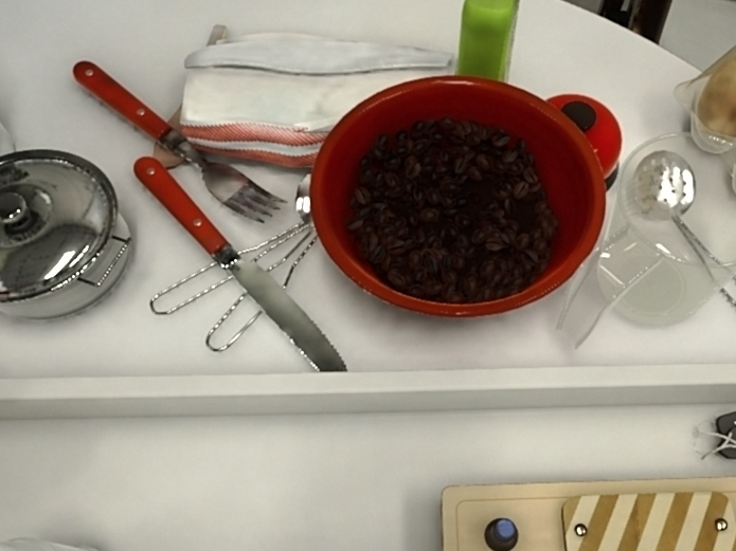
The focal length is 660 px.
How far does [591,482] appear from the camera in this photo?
0.297 m

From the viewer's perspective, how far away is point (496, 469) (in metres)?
0.334

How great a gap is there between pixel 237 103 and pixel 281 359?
0.166 meters

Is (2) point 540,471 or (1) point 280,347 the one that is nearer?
(2) point 540,471

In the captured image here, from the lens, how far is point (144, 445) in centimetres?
35.9

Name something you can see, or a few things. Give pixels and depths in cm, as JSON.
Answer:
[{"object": "clear measuring cup", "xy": [676, 230], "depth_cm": 38.9}, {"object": "red handled knife", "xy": [310, 347], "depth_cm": 38.0}, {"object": "green bottle", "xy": [489, 7], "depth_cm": 39.4}]

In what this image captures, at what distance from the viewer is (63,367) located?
39.3cm

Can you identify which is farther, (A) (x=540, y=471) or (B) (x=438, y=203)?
(B) (x=438, y=203)

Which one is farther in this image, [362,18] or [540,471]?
[362,18]

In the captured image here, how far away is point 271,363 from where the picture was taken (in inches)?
15.08

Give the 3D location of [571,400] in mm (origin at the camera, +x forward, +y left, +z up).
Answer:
(340, -111, -68)

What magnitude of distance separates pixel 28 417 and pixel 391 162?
0.244 meters

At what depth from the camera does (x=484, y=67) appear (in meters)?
0.425

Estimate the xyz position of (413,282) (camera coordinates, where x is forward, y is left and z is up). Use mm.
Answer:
(380, -28, -6)

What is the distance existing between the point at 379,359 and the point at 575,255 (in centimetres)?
12.4

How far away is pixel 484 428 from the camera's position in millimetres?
346

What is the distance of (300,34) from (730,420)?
1.266ft

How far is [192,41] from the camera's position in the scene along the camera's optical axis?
52.1 cm
